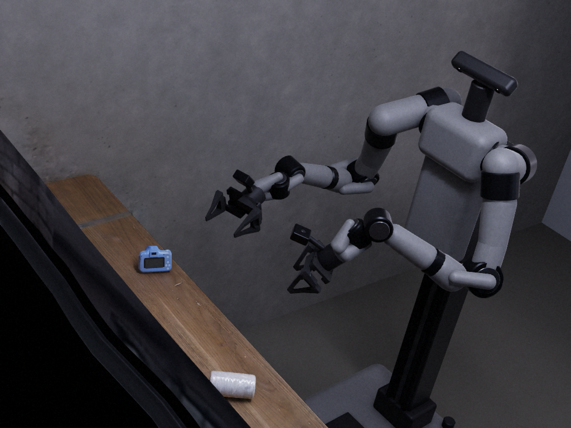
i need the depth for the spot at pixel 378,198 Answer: 3.36 m
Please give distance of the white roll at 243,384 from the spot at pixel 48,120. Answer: 0.95 m
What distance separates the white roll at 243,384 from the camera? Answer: 1.77 m
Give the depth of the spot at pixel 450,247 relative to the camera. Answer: 2.20 m
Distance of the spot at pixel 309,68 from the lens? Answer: 2.74 m
